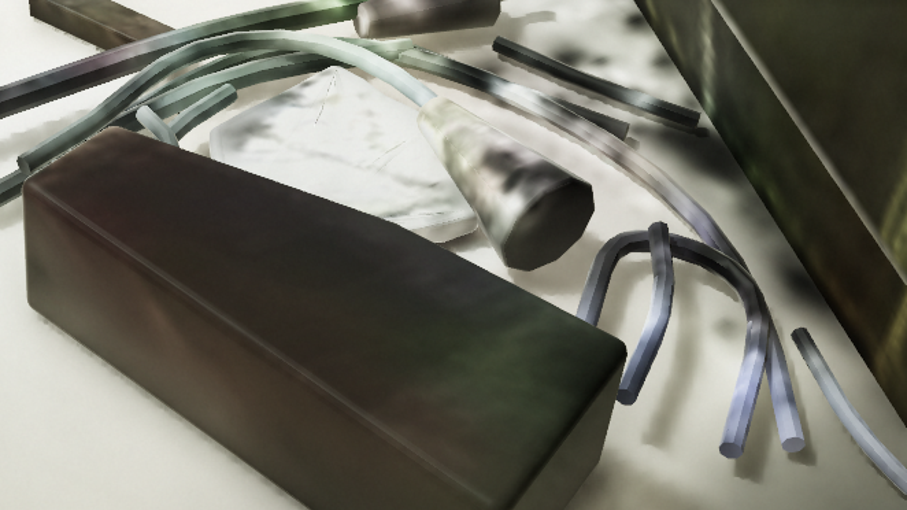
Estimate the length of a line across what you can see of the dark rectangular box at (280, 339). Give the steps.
Physical span: about 15.6 cm
Endpoints: (22, 205), (575, 493)
Span in pixels = sqrt((575 - 22)^2 + (493 - 205)^2) = 624 px
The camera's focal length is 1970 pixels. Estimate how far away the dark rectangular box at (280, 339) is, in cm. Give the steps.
Depth = focal length * physical span / span in pixels = 1970 * 15.6 / 624 = 49.2 cm
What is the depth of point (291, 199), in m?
0.50
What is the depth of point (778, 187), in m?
0.57
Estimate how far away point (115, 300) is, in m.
0.49
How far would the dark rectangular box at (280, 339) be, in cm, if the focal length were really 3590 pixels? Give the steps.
Depth = focal length * physical span / span in pixels = 3590 * 15.6 / 624 = 89.8 cm
